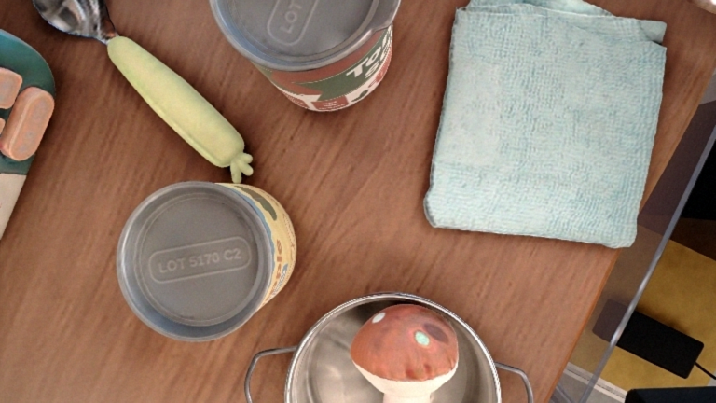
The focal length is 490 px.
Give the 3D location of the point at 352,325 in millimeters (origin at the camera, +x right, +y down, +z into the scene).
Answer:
(-3, 64, 254)

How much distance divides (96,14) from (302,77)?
0.149 meters

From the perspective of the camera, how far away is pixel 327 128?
25.4 cm

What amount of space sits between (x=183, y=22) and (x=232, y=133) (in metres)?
0.069

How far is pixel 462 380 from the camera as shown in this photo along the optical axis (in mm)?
252

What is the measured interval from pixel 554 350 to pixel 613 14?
17.2 cm

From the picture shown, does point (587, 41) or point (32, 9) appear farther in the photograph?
point (32, 9)

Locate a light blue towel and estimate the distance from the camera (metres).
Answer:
(505, 143), 0.240 metres

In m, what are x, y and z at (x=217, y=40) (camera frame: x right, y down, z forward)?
(-0.074, -0.084, 0.256)

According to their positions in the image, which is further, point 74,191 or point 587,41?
point 74,191

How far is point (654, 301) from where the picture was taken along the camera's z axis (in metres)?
0.750

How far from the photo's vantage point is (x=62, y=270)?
0.263 metres

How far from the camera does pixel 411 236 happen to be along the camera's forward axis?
253 mm

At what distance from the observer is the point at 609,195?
237mm

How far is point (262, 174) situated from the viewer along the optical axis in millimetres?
256

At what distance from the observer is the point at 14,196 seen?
0.257 metres

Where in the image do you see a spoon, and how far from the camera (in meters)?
[147, 76], 0.243 meters

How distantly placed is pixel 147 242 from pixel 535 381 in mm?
200

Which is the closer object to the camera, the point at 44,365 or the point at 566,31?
the point at 566,31
